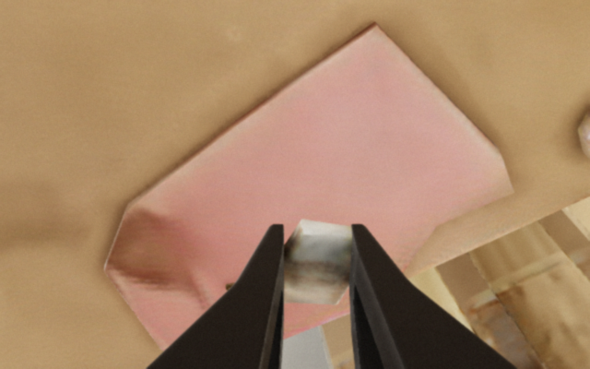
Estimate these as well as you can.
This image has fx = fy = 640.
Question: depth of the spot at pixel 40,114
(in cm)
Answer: 20.2 cm

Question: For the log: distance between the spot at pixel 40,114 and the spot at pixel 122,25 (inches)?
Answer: 1.6 in

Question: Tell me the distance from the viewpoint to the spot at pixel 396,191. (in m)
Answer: 0.239 m

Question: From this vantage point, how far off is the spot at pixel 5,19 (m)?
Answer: 0.182 m

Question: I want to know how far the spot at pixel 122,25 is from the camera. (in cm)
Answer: 18.8 cm

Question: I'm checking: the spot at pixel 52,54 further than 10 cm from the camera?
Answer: yes

